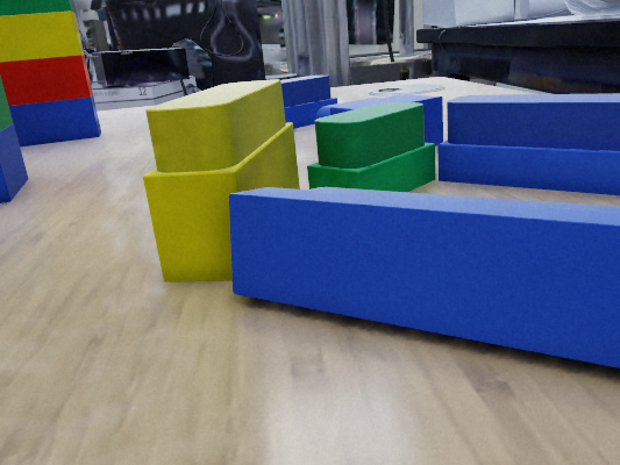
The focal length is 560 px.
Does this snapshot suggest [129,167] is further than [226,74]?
No

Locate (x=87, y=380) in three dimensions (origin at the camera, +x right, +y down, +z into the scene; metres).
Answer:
(-0.056, 0.037, 0.143)

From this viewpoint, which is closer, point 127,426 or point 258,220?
point 127,426

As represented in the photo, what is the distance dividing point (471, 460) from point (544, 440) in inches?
0.61

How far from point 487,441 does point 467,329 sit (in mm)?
33

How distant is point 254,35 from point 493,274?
85.5cm

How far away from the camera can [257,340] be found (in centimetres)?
15.4

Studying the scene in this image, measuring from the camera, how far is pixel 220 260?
0.625 feet

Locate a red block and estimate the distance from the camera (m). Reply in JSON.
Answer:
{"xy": [25, 77], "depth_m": 0.517}

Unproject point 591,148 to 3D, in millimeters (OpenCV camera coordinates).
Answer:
(122, -37, 239)

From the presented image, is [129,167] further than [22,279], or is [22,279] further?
[129,167]

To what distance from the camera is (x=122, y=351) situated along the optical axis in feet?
0.51

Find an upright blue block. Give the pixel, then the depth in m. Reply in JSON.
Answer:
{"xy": [543, 142], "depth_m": 0.251}

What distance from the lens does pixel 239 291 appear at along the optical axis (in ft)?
0.57

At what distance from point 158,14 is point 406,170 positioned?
169.5cm

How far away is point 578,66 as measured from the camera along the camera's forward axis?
70.8 cm

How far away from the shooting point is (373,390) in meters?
0.13

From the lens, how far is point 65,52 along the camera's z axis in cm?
52.0

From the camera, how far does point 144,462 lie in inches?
4.45

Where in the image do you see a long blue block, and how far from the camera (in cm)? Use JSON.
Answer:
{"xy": [513, 280], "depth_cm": 12.8}
